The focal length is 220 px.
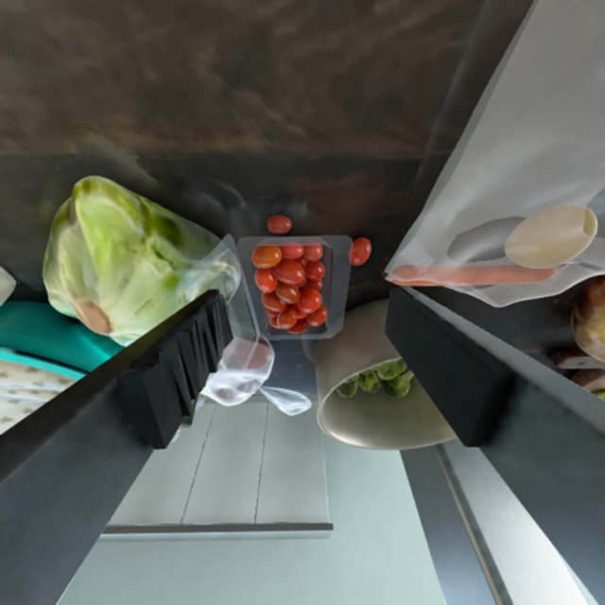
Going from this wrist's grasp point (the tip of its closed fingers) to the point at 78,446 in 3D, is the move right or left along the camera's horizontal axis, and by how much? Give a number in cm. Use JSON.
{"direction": "left", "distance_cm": 3.3}

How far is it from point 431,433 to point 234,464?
5.478ft

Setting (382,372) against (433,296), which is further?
(382,372)

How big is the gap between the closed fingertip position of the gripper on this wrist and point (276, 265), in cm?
14.8

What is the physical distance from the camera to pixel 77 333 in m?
0.273

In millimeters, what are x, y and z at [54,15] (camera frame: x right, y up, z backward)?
(-164, 189, -144)

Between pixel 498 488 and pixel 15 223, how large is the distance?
818mm

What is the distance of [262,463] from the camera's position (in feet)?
5.071

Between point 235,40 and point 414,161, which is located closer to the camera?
point 235,40

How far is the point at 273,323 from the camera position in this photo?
0.284 m

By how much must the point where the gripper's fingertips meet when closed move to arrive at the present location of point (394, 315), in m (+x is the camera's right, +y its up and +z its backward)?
(0.030, -0.001, 0.007)

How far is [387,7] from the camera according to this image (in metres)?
0.143

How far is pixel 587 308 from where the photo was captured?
28.6 centimetres

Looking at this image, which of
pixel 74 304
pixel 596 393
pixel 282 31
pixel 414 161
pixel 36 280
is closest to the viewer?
pixel 282 31

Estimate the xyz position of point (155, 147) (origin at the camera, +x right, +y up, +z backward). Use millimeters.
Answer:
(-128, 134, -190)

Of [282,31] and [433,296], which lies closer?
[282,31]

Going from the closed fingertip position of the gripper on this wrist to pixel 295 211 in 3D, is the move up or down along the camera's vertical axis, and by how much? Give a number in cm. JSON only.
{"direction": "up", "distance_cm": 9.8}

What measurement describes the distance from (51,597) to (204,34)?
0.255 m

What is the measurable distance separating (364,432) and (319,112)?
0.419 m

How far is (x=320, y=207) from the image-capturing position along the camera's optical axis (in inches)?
8.79

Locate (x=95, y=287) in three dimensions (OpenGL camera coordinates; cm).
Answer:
(-16.0, 1.1, -16.9)

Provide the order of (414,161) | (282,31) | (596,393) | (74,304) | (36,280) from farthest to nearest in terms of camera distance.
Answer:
(596,393)
(36,280)
(414,161)
(74,304)
(282,31)

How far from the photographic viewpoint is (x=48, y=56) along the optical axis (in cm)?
15.6

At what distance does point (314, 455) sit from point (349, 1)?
76.07 inches

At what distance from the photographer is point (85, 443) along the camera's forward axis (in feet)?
0.103

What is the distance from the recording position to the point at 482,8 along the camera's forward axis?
0.472 feet

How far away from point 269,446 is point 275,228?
182.6 cm
